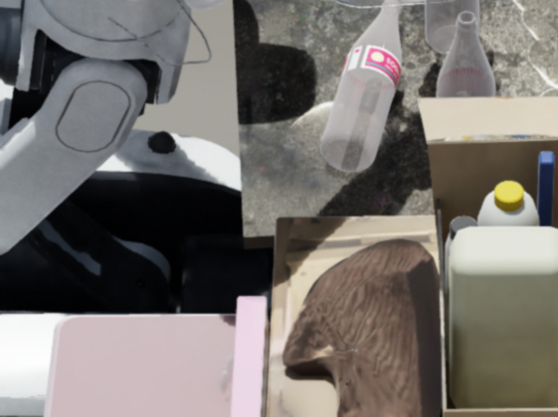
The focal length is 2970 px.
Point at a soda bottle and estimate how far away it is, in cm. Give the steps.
Pixel: (383, 53)
Opposite edges: (341, 75), (395, 92)
Apparent span = √((395 - 341)² + (92 - 75)²) = 57 px
Real span ≈ 8.4 cm
Distance from the camera = focal length · real span / apparent span = 2970 · 8.4 / 57 = 437.7 cm
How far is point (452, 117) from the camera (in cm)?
394.8
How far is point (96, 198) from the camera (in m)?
4.983
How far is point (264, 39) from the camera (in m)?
4.491
